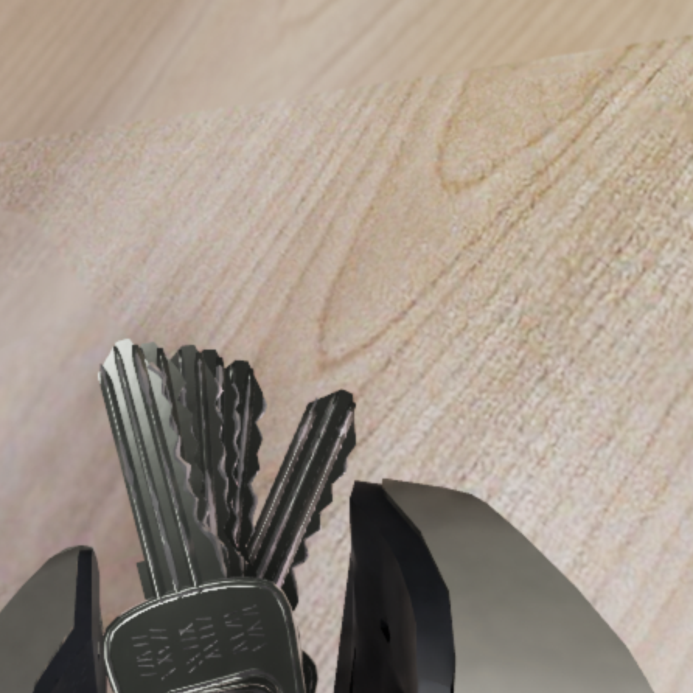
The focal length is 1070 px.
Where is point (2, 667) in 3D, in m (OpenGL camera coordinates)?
(-0.033, -0.031, -0.098)

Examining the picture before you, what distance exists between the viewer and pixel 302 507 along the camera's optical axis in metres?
0.137

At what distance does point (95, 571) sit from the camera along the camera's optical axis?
4.58 inches

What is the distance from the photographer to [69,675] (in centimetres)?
10.0

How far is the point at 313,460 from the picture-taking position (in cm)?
13.8

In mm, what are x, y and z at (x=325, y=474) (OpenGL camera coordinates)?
(-3, -17, -138)

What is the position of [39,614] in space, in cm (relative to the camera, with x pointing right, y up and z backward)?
(-3.1, -2.7, -10.4)

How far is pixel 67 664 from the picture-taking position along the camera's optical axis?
0.099m

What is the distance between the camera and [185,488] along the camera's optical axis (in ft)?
0.420

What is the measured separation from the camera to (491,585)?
0.086m

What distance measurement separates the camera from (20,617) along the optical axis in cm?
10.4

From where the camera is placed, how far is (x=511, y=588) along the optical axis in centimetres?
8.6
